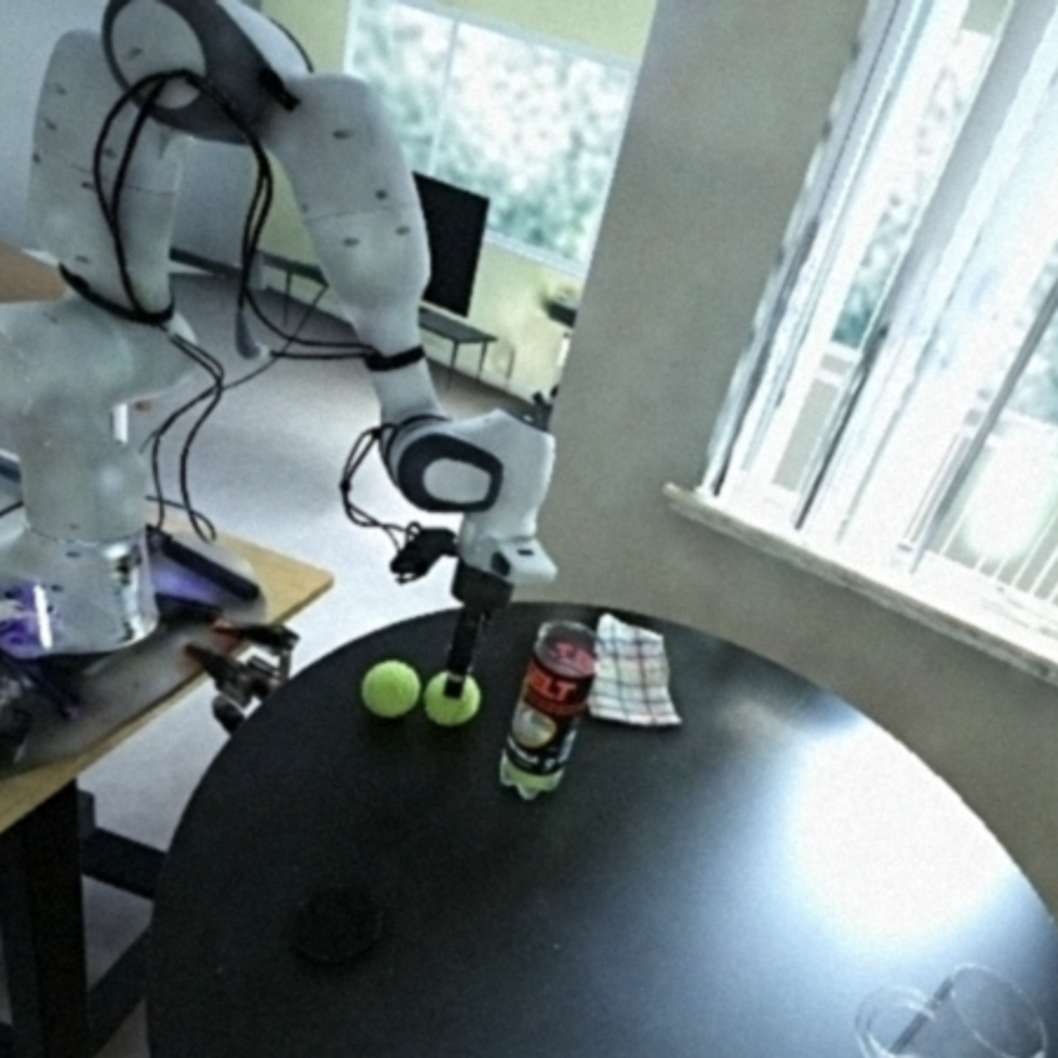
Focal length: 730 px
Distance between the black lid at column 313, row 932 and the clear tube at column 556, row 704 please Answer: 30.4 centimetres.
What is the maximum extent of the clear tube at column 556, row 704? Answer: 20.9 centimetres.
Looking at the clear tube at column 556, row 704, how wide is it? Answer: 7.4 centimetres.
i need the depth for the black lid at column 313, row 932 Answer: 64.9 centimetres.
